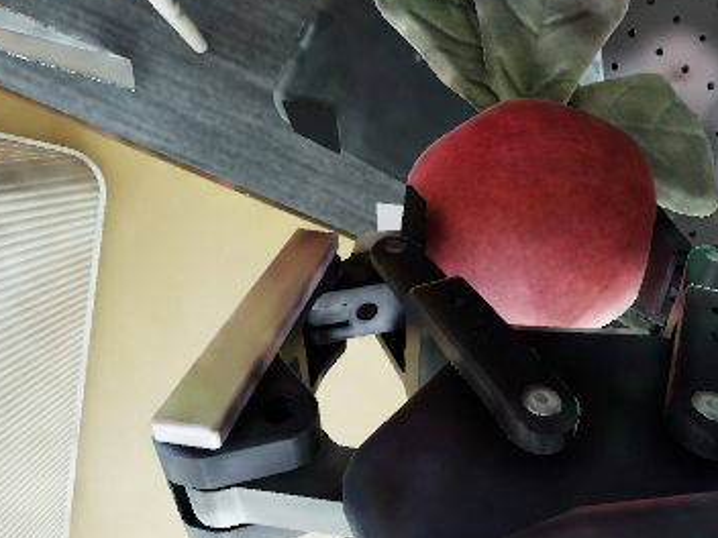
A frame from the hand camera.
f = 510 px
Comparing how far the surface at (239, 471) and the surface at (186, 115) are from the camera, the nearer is the surface at (239, 471).
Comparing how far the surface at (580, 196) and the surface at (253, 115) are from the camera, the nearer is the surface at (580, 196).
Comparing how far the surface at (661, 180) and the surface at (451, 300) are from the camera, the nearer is the surface at (451, 300).
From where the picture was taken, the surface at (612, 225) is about 5 inches away.
